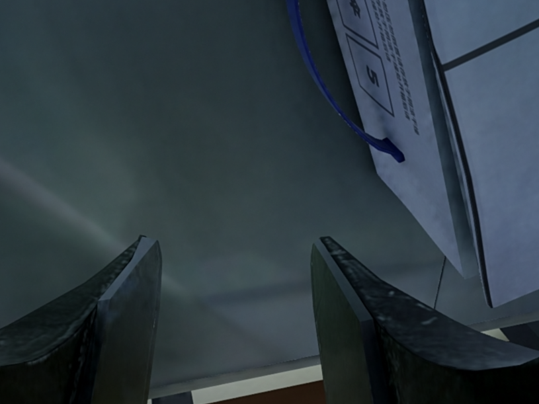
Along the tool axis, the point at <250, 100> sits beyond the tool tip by 4.6 inches.
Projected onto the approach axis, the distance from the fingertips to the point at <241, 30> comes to 5.0 inches.
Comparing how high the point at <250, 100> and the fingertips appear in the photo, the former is higher.
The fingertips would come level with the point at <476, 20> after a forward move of 2.0 inches.
